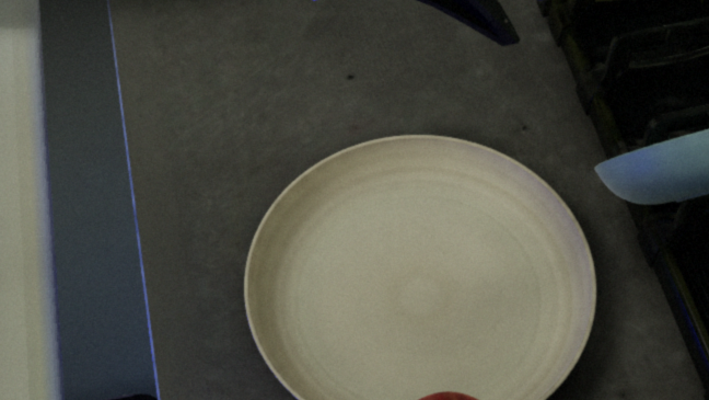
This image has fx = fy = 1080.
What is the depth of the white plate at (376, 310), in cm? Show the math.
Physical size ≈ 20.0 cm
Edge pixels: (245, 303), (593, 263)
Size in pixels = √((593 - 245)² + (303 - 263)²) = 350 px
Distance from the camera = focal length × physical size / size in pixels = 1080 × 20.0 / 350 = 61.7 cm
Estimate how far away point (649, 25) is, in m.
0.732
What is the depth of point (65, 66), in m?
1.685
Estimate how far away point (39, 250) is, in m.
0.644
